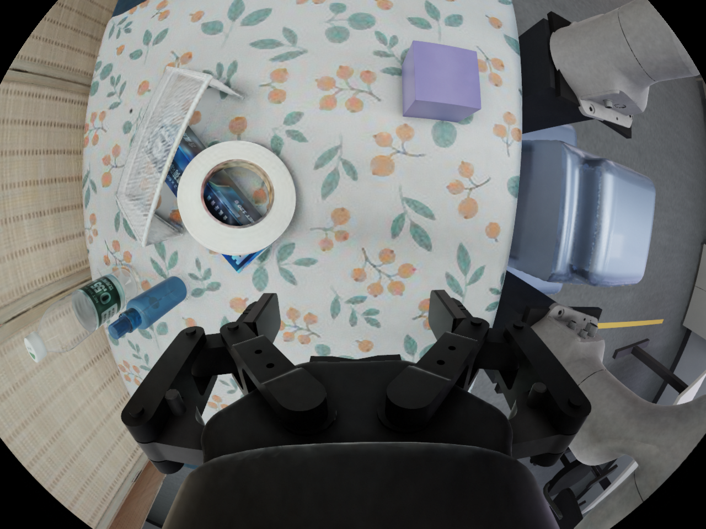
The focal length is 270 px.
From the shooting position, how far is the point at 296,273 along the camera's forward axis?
348 millimetres

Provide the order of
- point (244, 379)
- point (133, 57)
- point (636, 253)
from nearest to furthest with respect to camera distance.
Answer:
point (244, 379) < point (133, 57) < point (636, 253)

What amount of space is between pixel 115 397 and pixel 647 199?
1.24m

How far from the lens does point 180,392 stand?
0.233ft

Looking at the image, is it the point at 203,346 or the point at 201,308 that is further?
the point at 201,308

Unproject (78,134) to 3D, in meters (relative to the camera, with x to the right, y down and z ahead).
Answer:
(-0.657, -0.312, 0.358)

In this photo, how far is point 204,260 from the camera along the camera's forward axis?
1.123 feet

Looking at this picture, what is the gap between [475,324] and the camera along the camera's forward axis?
10.2 cm

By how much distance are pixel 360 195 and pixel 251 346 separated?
10.44 inches

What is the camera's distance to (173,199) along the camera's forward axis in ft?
1.04

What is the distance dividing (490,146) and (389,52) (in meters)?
0.18

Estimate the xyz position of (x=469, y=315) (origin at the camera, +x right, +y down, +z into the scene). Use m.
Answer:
(0.056, 0.024, 0.121)

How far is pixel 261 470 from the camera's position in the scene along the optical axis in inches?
0.98

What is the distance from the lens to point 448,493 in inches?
0.82

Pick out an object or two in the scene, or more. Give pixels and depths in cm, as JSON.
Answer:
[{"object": "white mesh rack", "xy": [138, 187], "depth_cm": 24.9}, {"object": "small blue bottle", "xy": [159, 305], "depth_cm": 28.7}, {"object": "purple cube", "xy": [424, 82], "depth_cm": 22.0}, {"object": "clear water bottle", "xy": [90, 307], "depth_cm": 23.9}]

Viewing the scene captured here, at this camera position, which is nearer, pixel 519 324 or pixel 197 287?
pixel 519 324

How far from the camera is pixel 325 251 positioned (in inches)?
13.38

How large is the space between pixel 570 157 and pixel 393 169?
33.6cm
